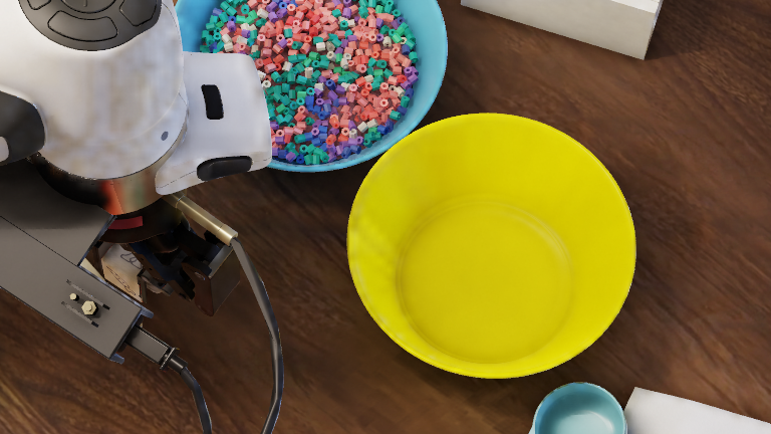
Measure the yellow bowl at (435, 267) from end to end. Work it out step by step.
Real size ≈ 17.7 cm
Opposite edges: (347, 246), (636, 246)
Size in pixels = 636 - 347 = 289 px
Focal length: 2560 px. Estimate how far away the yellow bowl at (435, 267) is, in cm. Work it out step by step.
Distance from the camera = focal length · real size / size in pixels = 2560 · 17.7 / 289 = 156.8 cm
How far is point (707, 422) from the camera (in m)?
1.582
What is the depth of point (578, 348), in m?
1.538
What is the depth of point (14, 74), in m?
1.267
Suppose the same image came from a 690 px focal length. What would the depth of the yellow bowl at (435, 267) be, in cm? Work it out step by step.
Distance from the camera = focal length · real size / size in pixels = 690 · 17.7 / 289 = 42.3 cm
